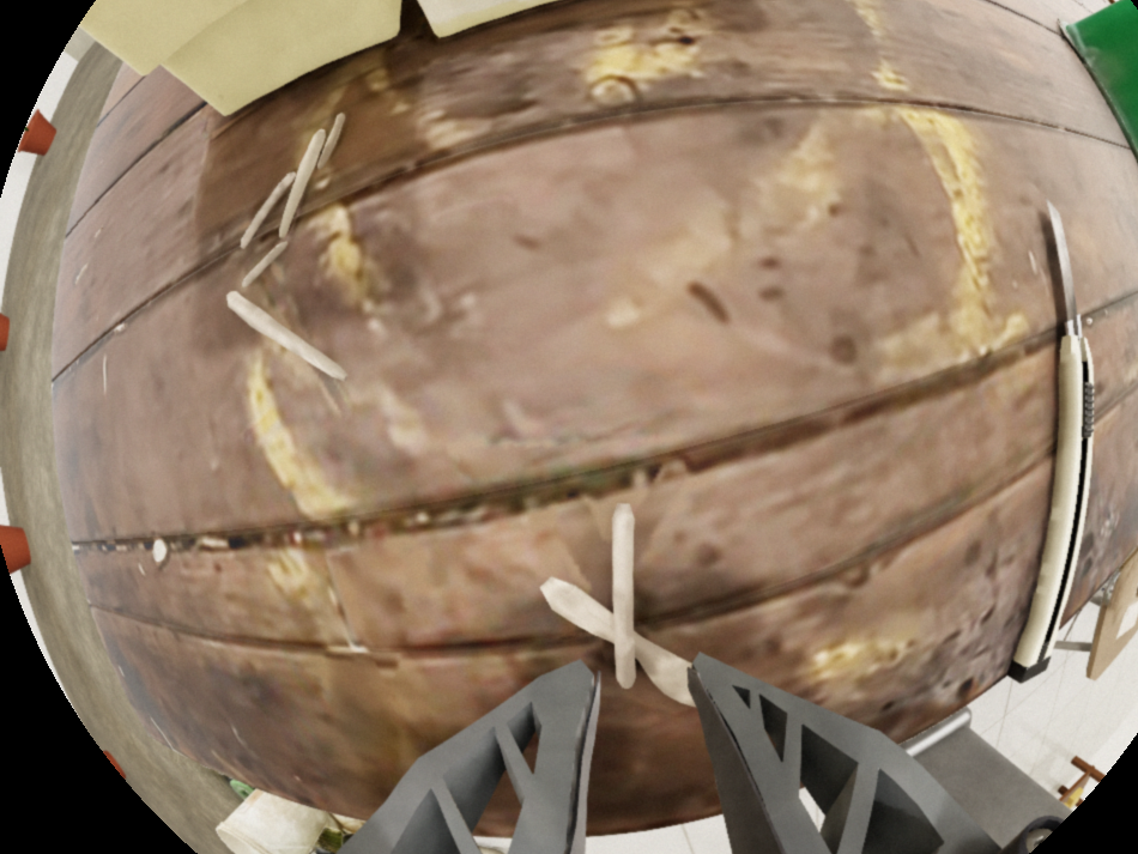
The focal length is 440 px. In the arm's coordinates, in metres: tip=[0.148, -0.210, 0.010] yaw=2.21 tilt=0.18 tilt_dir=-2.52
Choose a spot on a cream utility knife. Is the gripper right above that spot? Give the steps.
Cream utility knife: pixel (1070, 533)
Where the gripper would land: (635, 618)
Offset right in the picture ~ 0.158 m
Offset up in the picture ~ 0.003 m
Picture right, in the arm's axes = (cos(yaw), sin(yaw)) = (cos(2.21), sin(2.21)) = (-0.597, 0.803)
Picture up, in the arm's axes = (-sin(yaw), cos(yaw)) = (-0.803, -0.597)
Move = offset right * picture right + offset up * picture up = 0.158 * (-0.597, 0.803) + 0.003 * (-0.803, -0.597) = (-0.097, 0.125) m
New position = tip + move = (0.148, -0.210) + (-0.097, 0.125) = (0.051, -0.085) m
Distance to move = sqrt((-0.097)**2 + 0.125**2) = 0.158 m
Lined up (within 0.02 m)? 0.158 >= 0.02, so no
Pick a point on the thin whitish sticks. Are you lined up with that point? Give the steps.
Thin whitish sticks: pixel (236, 298)
Where the gripper would land: (635, 618)
Offset right in the picture ~ -0.125 m
Offset up in the picture ~ 0.084 m
Picture right, in the arm's axes = (cos(yaw), sin(yaw)) = (cos(2.21), sin(2.21)) = (-0.597, 0.803)
Picture up, in the arm's axes = (-sin(yaw), cos(yaw)) = (-0.803, -0.597)
Move = offset right * picture right + offset up * picture up = -0.125 * (-0.597, 0.803) + 0.084 * (-0.803, -0.597) = (0.007, -0.151) m
New position = tip + move = (0.148, -0.210) + (0.007, -0.151) = (0.155, -0.361) m
Distance to move = sqrt(0.007**2 + (-0.151)**2) = 0.151 m
Lined up (within 0.02 m)? 0.151 >= 0.02, so no
